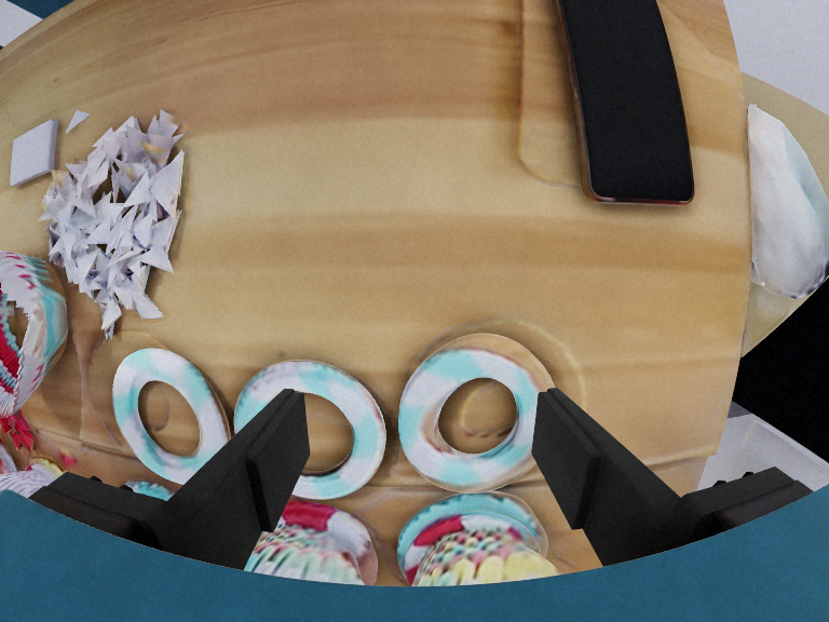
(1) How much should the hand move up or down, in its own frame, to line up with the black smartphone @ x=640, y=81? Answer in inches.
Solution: 6.3 inches up
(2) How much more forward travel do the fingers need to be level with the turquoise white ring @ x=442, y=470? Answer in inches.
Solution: 3.3 inches
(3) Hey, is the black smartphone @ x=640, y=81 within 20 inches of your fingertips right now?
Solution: yes
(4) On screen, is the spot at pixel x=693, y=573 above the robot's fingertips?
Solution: no
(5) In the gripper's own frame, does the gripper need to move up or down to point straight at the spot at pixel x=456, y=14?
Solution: up
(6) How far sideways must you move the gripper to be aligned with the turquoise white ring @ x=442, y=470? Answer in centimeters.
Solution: 1.4 centimeters to the right
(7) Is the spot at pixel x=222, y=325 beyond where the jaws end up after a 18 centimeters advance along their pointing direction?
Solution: no
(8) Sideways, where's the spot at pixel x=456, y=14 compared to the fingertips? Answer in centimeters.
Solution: 2.2 centimeters to the right
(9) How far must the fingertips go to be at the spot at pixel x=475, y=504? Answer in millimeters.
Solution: 141 millimeters
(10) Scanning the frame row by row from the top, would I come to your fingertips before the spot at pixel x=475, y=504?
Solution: yes
